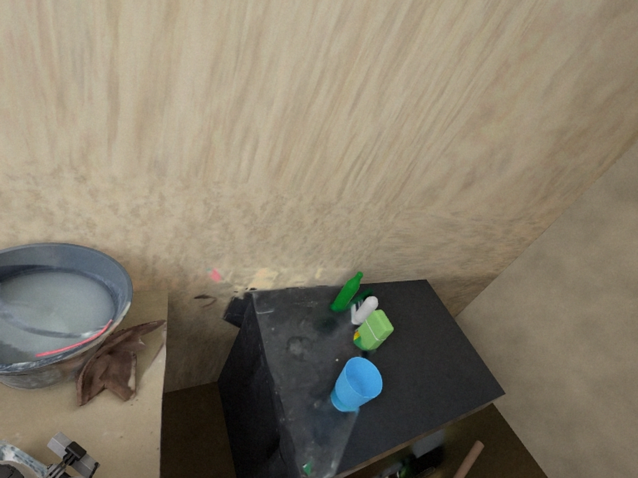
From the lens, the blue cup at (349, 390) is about 35.2 inches away.
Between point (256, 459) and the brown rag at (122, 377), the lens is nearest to the brown rag at (122, 377).
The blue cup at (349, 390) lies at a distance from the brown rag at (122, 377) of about 22.4 inches.
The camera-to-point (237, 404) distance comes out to 49.4 inches.
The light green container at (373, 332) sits 43.4 inches from the camera.
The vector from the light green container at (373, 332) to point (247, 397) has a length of 20.5 inches.
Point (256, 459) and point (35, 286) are 34.0 inches apart.
